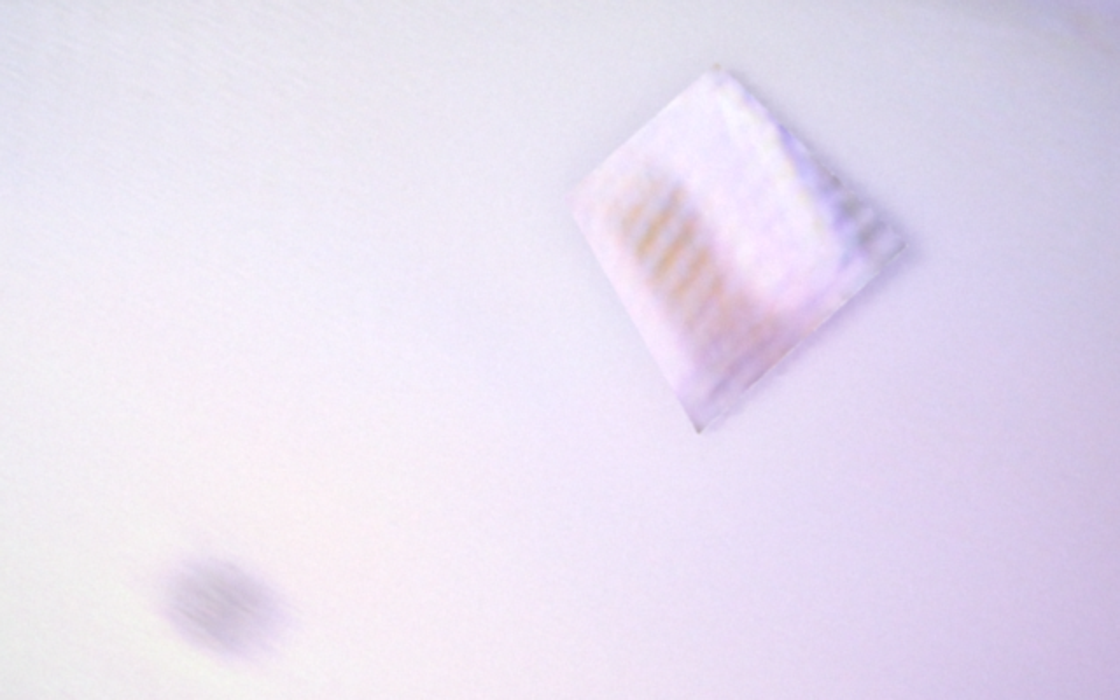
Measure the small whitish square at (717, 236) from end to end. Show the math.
Real size ~ 4.3 cm
Edges: (630, 316), (811, 152)
Apparent size = sqrt((811 - 630)**2 + (316 - 152)**2) = 244 px
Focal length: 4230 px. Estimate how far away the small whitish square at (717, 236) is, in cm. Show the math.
Distance = focal length * real size / apparent size = 4230 * 4.3 / 244 = 74.5 cm
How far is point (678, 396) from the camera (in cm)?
73.6
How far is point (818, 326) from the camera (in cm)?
72.7
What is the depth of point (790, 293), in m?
0.731
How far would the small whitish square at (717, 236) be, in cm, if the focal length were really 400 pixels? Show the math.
Distance = focal length * real size / apparent size = 400 * 4.3 / 244 = 7.0 cm
